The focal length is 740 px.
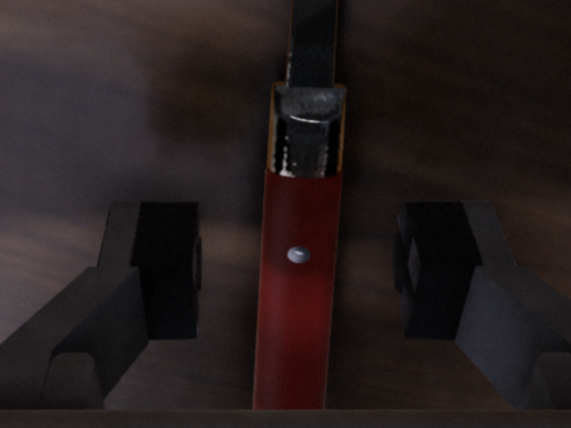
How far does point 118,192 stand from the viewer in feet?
0.471

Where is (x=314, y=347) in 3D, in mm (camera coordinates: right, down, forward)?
(6, 28, 159)

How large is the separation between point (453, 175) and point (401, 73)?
0.085 feet

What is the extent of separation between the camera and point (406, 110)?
0.133m

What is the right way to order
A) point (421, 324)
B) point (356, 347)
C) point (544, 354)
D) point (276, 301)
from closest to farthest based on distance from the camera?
point (544, 354) < point (421, 324) < point (276, 301) < point (356, 347)

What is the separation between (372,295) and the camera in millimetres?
166

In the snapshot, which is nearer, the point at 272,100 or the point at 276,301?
the point at 272,100

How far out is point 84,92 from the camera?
0.128 m

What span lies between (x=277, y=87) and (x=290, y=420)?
6.0 cm

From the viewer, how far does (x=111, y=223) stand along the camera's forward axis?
0.118 m

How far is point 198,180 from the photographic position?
5.59 inches

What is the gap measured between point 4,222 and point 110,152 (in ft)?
0.097

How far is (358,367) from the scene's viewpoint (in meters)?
0.183

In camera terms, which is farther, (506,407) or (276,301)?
(506,407)

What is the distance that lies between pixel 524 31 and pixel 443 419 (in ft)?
0.226

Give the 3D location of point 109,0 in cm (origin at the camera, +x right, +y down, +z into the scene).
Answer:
(-2.8, -3.4, 11.7)

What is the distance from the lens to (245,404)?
0.192 metres
